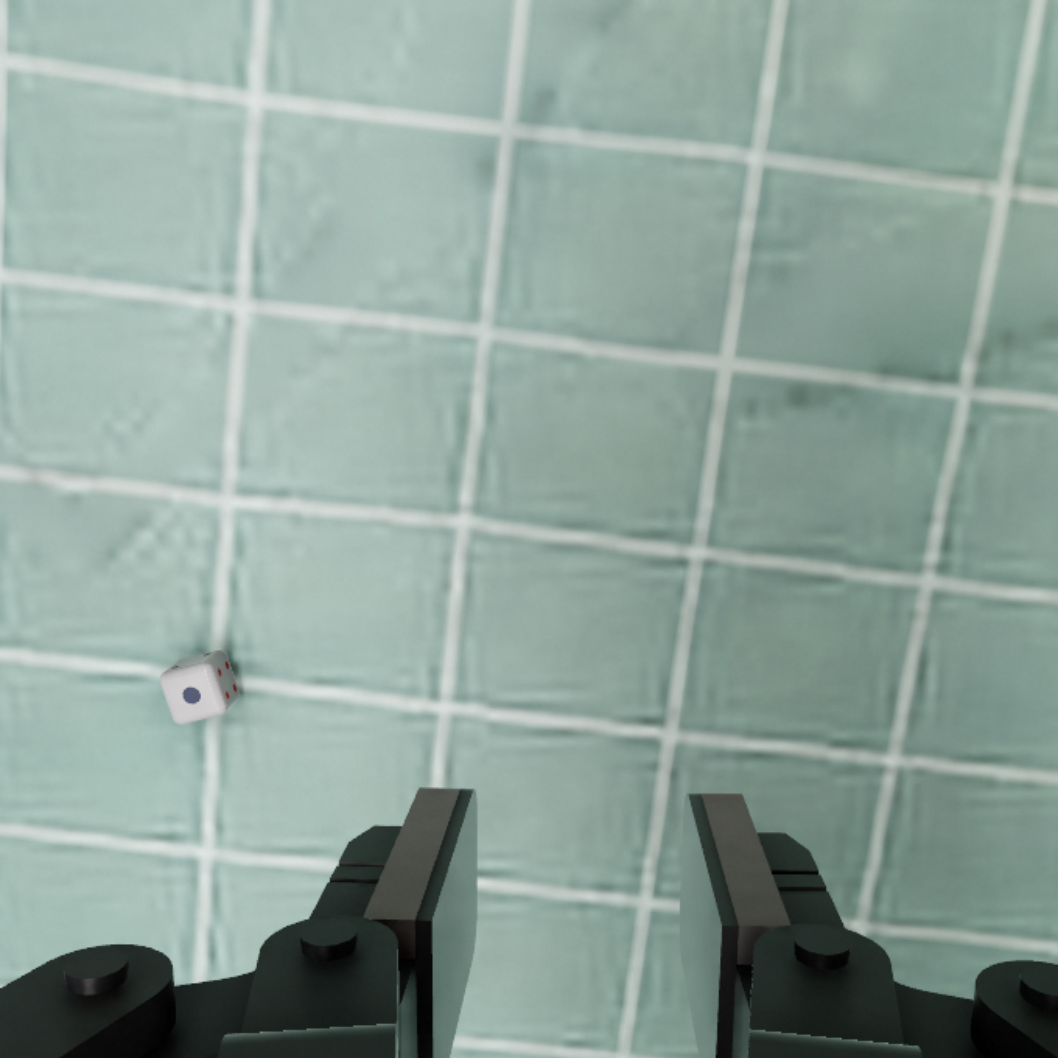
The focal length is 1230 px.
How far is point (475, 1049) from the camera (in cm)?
27.7
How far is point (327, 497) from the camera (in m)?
0.248
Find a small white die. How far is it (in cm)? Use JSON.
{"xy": [199, 679], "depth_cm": 24.5}
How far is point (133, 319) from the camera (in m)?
0.240
